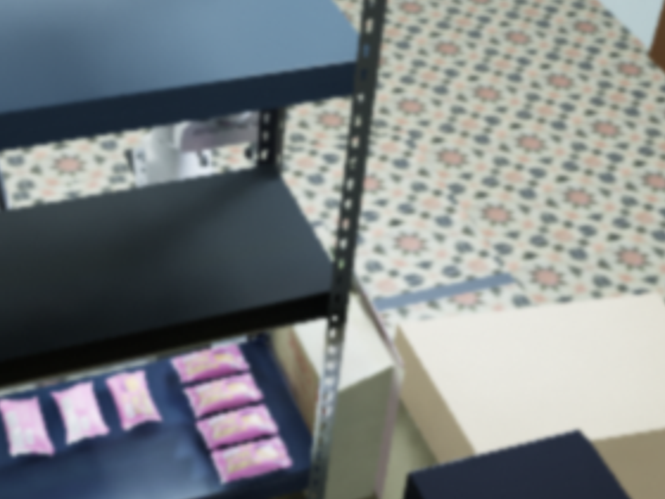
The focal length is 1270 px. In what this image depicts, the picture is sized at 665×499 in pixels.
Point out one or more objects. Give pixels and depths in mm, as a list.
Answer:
- pink packet (241, 390): 2361 mm

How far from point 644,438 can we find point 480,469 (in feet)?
1.93

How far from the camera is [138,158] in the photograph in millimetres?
2863

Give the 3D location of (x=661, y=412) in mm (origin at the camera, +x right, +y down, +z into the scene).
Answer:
(655, 325, 2536)

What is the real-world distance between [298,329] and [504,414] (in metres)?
0.47

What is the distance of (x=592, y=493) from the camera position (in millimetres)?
2033

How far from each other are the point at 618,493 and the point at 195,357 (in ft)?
2.73

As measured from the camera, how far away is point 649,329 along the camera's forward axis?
107.25 inches

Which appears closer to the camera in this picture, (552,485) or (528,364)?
(552,485)

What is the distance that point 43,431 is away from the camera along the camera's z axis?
2.25 m

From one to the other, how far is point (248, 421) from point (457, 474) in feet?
1.45

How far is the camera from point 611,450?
249.9 cm

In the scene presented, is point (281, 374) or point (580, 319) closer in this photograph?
point (281, 374)

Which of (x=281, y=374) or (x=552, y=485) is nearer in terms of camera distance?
(x=552, y=485)

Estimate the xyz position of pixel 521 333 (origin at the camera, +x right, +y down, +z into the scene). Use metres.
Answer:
(0.397, 0.178, 2.678)

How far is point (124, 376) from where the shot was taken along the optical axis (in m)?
2.38

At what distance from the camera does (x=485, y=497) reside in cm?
200.7

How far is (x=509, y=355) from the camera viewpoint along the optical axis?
2625mm
